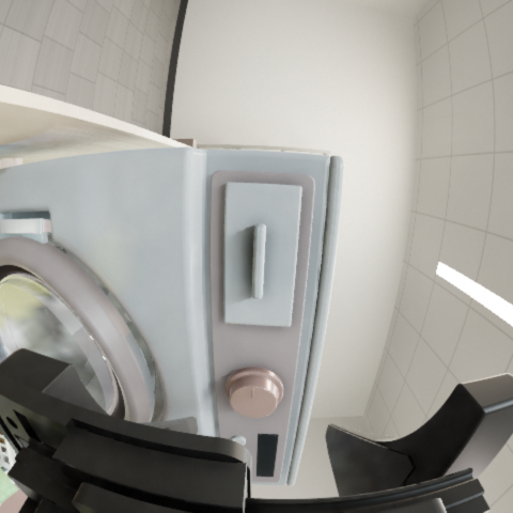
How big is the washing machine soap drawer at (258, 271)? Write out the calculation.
True span ~ 9.9 cm
Edges: (256, 324), (264, 183)
Apparent span = sqrt((264 - 256)**2 + (324 - 183)**2) = 141 px
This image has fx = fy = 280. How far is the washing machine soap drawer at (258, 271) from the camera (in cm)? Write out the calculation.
Depth = focal length * true span / apparent span = 280 * 9.9 / 141 = 19.7 cm
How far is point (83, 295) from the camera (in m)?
0.167
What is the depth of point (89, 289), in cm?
17.2
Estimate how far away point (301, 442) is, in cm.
24.3
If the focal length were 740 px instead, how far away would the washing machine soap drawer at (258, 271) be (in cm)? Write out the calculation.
Depth = focal length * true span / apparent span = 740 * 9.9 / 141 = 52.0 cm
